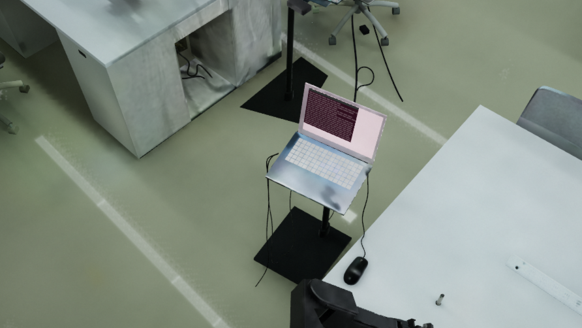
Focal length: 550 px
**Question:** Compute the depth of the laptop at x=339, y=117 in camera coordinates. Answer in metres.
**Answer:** 1.96

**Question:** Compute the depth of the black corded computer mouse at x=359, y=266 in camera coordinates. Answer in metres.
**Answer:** 1.93

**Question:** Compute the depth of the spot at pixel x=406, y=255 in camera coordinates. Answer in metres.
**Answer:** 2.00

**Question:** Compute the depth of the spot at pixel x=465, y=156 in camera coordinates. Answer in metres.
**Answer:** 2.28

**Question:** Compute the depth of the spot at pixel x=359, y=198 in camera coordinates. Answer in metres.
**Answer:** 3.04

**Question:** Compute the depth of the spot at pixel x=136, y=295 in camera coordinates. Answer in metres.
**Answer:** 2.70

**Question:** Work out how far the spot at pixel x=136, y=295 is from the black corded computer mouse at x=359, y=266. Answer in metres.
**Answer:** 1.29

